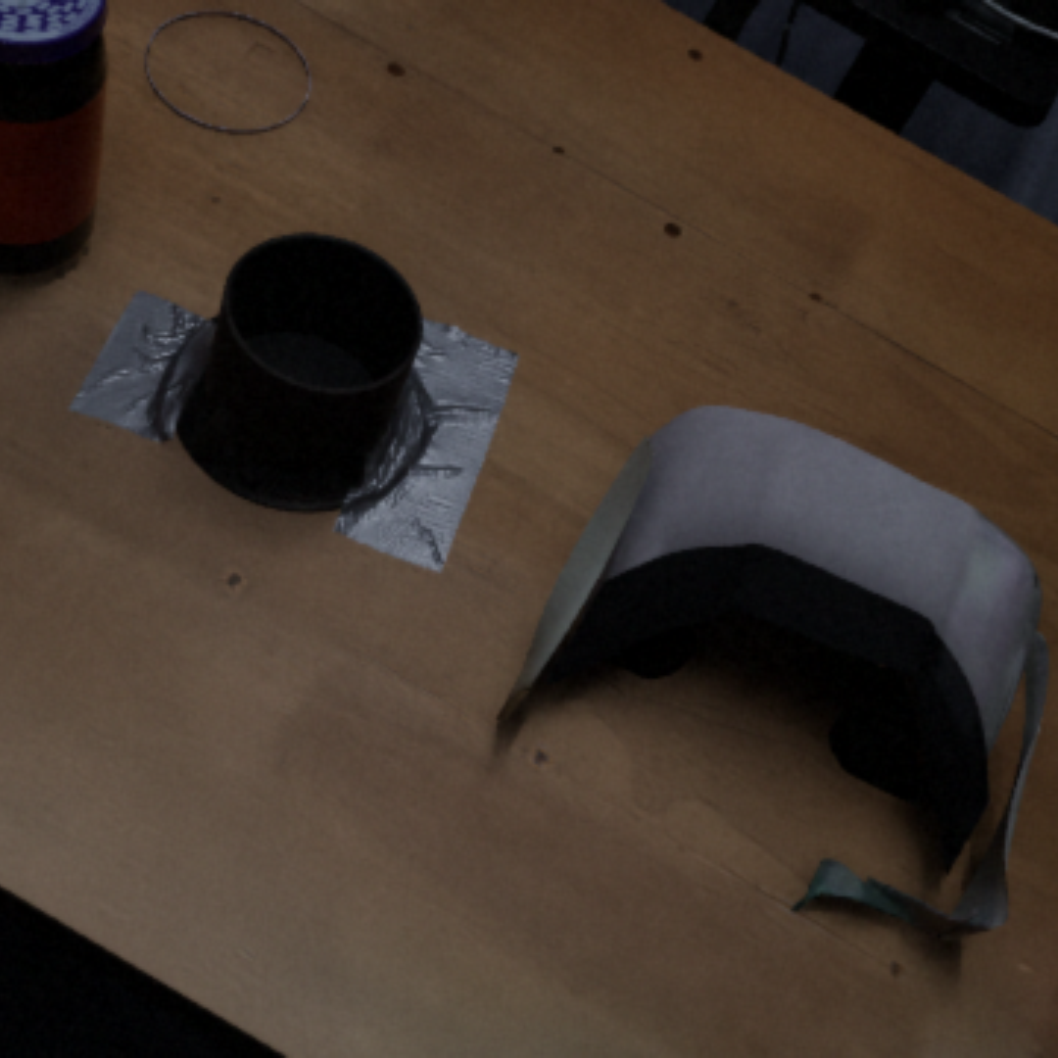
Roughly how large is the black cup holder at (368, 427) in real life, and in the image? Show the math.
True span ≈ 16.5 cm
Edges: (139, 291), (481, 462)
Apparent span = √((481 - 139)² + (462 - 291)²) = 382 px
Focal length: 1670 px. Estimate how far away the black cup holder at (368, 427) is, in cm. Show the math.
Distance from the camera = focal length × true span / apparent span = 1670 × 16.5 / 382 = 72.1 cm
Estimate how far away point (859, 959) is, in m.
0.644
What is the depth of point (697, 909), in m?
0.637
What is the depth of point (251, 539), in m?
0.670
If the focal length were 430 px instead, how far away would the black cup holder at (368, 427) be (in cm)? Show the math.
Distance from the camera = focal length × true span / apparent span = 430 × 16.5 / 382 = 18.6 cm
